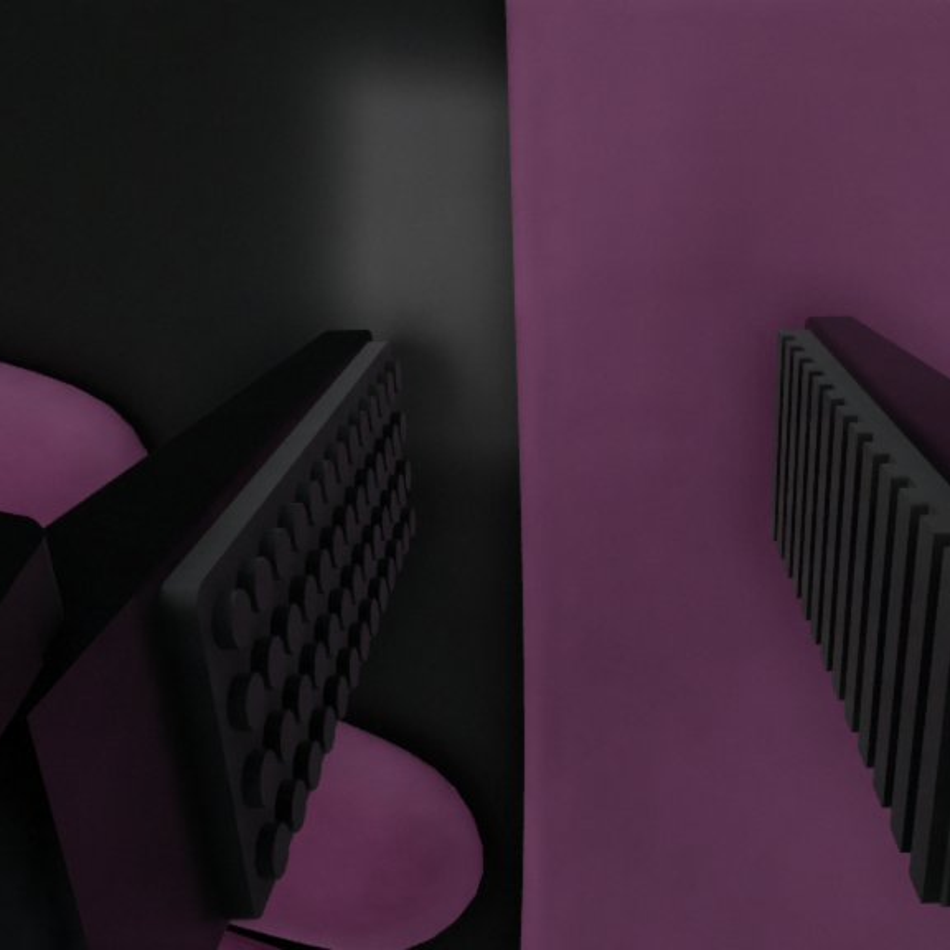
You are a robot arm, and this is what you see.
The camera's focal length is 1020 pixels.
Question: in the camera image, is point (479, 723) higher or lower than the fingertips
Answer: lower

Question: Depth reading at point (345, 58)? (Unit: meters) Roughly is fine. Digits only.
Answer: 0.12

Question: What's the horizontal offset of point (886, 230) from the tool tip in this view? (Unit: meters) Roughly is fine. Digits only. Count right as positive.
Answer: +0.03

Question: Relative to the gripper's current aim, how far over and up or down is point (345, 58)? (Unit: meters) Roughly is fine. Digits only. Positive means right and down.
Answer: [-0.03, -0.04]

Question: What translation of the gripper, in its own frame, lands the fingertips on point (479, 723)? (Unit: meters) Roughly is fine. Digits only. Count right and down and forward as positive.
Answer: [-0.01, +0.04, +0.01]

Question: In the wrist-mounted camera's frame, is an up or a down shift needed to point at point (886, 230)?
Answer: up

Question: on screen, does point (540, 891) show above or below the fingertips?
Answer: below

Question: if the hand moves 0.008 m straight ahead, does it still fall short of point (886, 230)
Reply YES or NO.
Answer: YES

